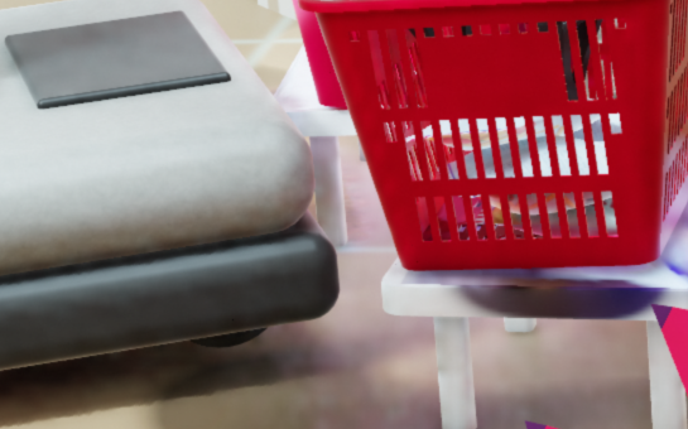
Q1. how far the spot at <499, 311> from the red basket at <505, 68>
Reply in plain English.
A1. The straight-line distance between the spot at <499, 311> and the red basket at <505, 68> is 0.17 m.

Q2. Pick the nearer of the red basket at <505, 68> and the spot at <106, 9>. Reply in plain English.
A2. Between the spot at <106, 9> and the red basket at <505, 68>, the nearer to the camera turns out to be the red basket at <505, 68>.

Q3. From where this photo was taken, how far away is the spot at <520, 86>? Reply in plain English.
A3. The distance from the camera to the spot at <520, 86> is 2.21 m.

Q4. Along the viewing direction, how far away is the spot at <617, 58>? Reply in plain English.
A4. From the look of it, the spot at <617, 58> is 2.18 m from the camera.

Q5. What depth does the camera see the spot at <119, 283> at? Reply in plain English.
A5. From the viewpoint of this photo, the spot at <119, 283> is 2.41 m away.

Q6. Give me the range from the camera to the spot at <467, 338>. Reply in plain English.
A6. The spot at <467, 338> has a depth from the camera of 2.33 m.

